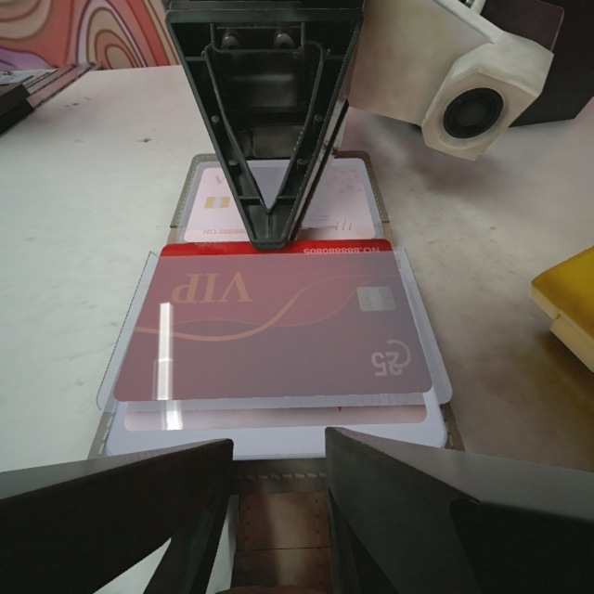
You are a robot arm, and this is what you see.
**Question:** How far are you from the red card at x=371, y=247? Measure from the fingertips.
**Answer:** 7.3 cm

**Question:** Does aligning the hand with the surface at x=45, y=332 involve moving right? Write 1 for yes and 0 for no.
**Answer:** 0

**Question:** fingers to the surface at x=13, y=237 how far
**Answer:** 17.9 cm

**Question:** How much farther forward along the gripper's axis is the surface at x=331, y=147 than the fingertips?
**Answer:** 2.5 cm

**Question:** For the next grasp on the surface at x=331, y=147, shift left or shift right?
**Answer:** right

